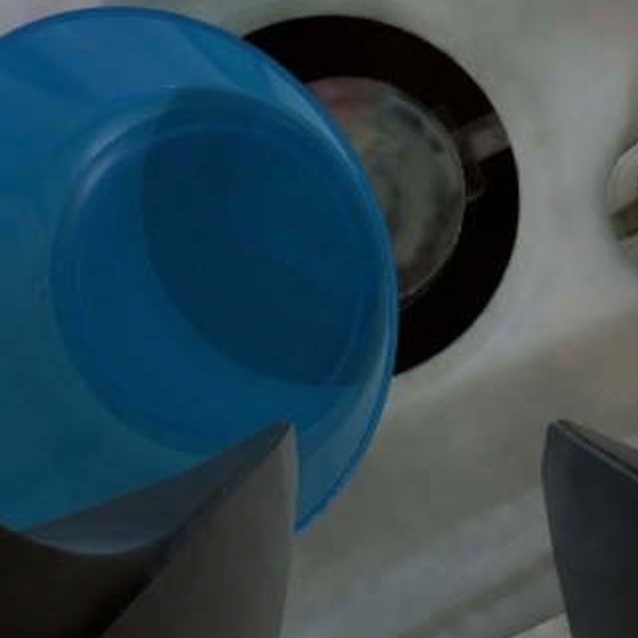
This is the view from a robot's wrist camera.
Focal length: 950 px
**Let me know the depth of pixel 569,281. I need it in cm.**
about 25cm

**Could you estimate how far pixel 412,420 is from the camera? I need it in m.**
about 0.25m

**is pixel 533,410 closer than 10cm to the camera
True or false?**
false

